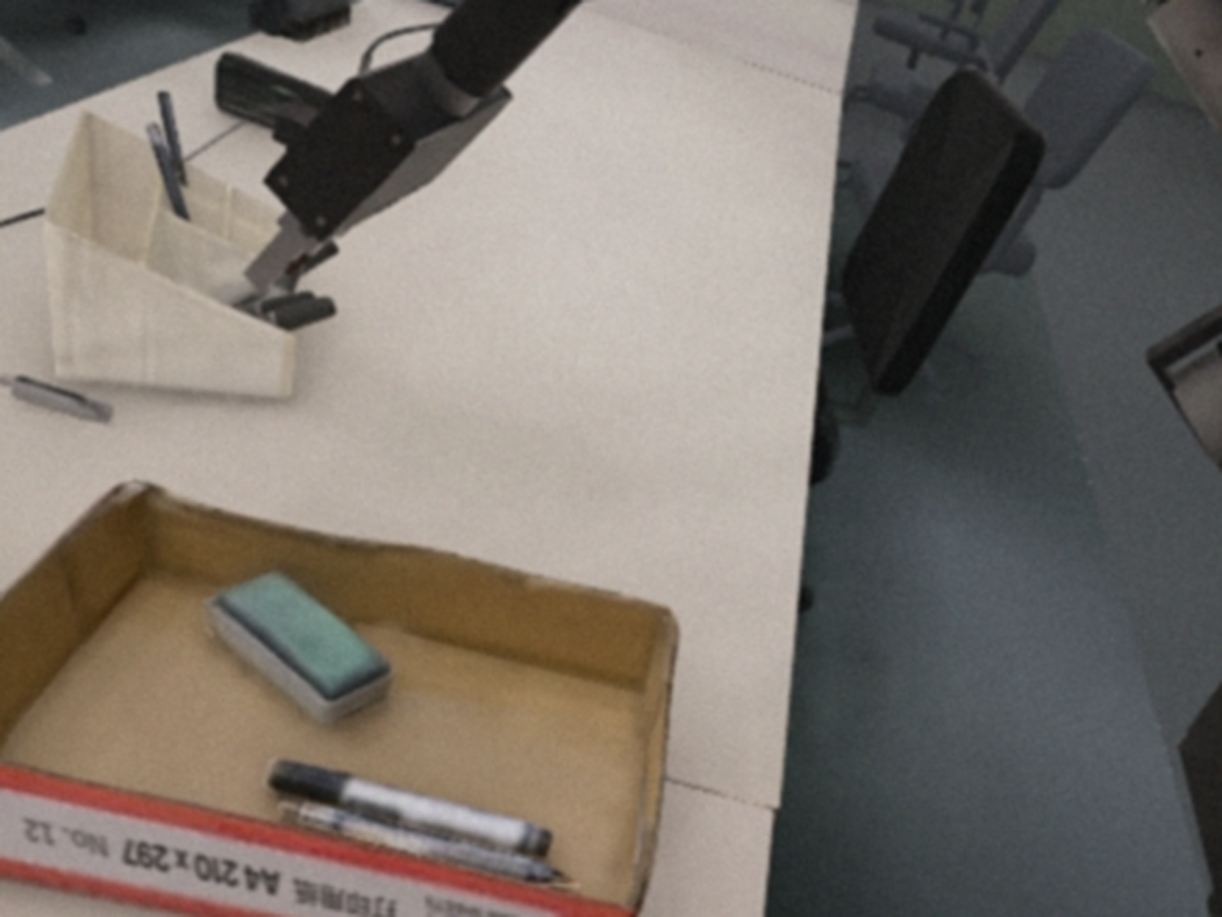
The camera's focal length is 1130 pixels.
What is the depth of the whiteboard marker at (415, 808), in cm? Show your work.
Actual span ≈ 14.8 cm
Endpoints: (267, 771), (549, 843)
Apparent span = √((549 − 267)² + (843 − 771)²) = 291 px
Distance = focal length × actual span / apparent span = 1130 × 14.8 / 291 = 57.5 cm
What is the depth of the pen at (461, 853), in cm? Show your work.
Actual span ≈ 15.8 cm
Endpoints: (277, 806), (579, 884)
Apparent span = √((579 − 277)² + (884 − 806)²) = 312 px
Distance = focal length × actual span / apparent span = 1130 × 15.8 / 312 = 57.2 cm
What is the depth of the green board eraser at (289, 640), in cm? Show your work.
Actual span ≈ 10.5 cm
Endpoints: (227, 589), (369, 705)
Apparent span = √((369 − 227)² + (705 − 589)²) = 183 px
Distance = focal length × actual span / apparent span = 1130 × 10.5 / 183 = 64.8 cm
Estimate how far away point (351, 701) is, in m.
0.63
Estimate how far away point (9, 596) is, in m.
0.56
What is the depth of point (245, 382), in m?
0.86
